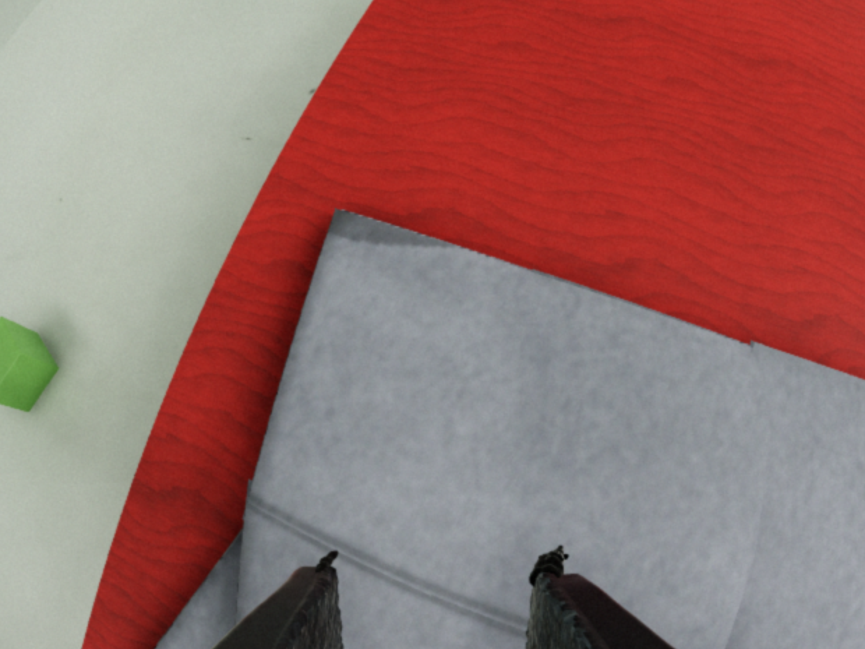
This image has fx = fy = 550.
So is the spot at pixel <734, 85> closer to the fingertips, or the green block?
The spot at pixel <734, 85>
Please report the left/right offset of the spot at pixel <196, 579> from the gripper. [m]
Left: 0.069 meters
Along the line the hand is pointing, how far ahead of the fingertips does the spot at pixel <196, 579> lie? [m]
0.069 meters
